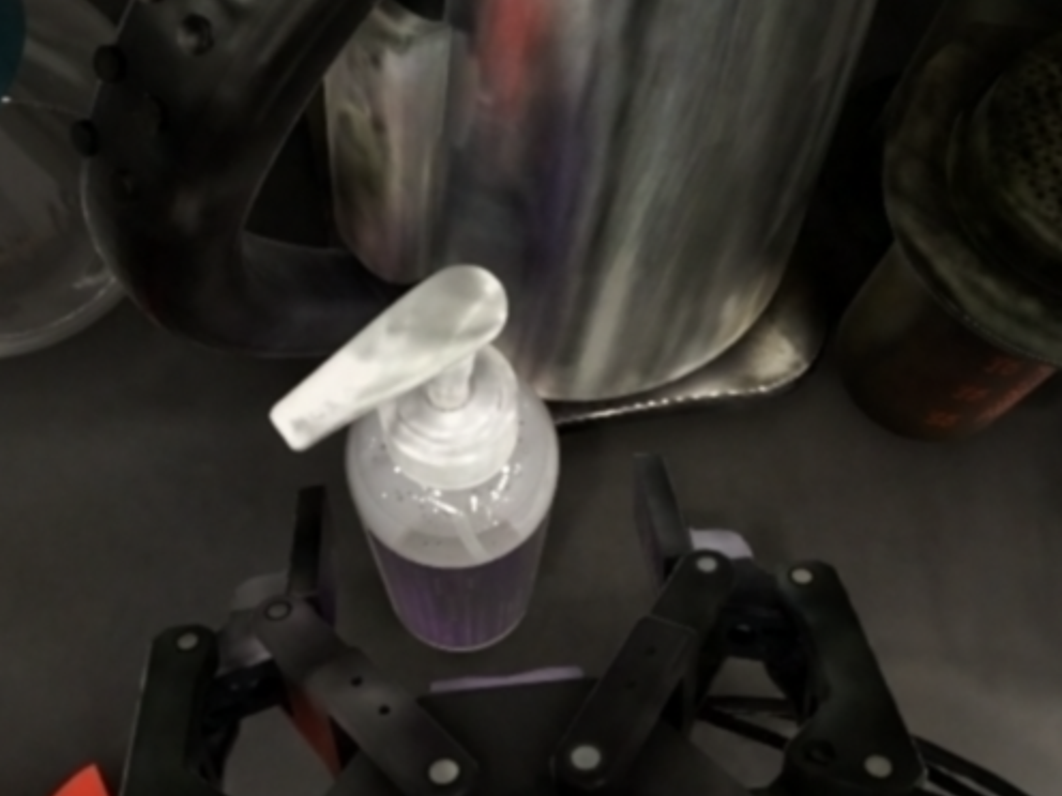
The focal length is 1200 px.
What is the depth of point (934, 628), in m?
0.395
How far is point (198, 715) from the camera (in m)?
0.229
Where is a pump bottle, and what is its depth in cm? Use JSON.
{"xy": [487, 446], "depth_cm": 22.4}
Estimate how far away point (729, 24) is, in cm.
23.4
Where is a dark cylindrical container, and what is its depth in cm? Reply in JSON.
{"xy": [953, 330], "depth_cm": 34.0}
